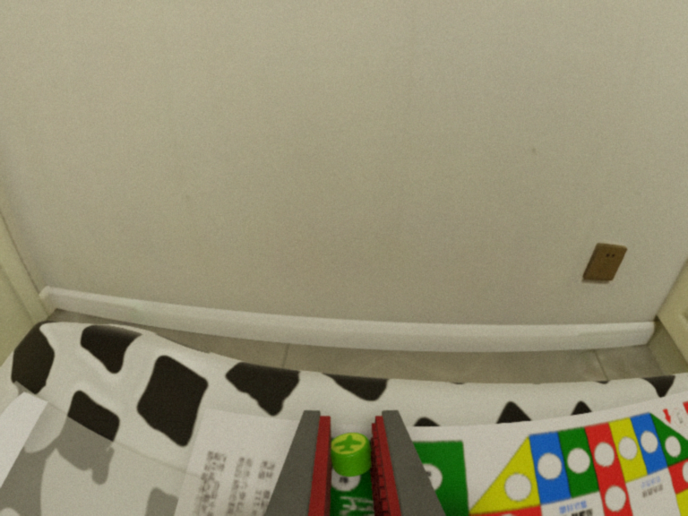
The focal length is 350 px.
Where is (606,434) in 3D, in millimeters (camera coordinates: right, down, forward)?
(104, 70, 100)

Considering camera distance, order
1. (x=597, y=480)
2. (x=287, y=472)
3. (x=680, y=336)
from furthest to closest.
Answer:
(x=680, y=336) > (x=597, y=480) > (x=287, y=472)

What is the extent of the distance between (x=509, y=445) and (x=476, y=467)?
16mm

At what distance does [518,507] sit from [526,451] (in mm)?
22

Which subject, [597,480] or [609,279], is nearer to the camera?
[597,480]

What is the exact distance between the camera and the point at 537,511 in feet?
0.273

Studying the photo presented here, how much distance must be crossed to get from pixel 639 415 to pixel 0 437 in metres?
0.267

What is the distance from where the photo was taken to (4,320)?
647mm

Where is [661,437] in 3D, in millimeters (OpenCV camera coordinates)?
(135, 76, 92)

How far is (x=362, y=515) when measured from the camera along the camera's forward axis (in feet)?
0.290

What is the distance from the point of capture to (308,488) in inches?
2.38

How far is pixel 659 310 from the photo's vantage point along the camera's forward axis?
68.7cm

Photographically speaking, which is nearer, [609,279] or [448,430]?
[448,430]

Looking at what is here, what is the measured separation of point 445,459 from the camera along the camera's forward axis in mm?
103

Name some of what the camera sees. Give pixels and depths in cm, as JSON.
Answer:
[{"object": "wall power socket", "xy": [601, 270], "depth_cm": 62.7}]

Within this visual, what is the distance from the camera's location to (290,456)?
7.1cm

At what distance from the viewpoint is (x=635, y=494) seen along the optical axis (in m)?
0.078

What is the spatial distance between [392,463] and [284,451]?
0.051 meters
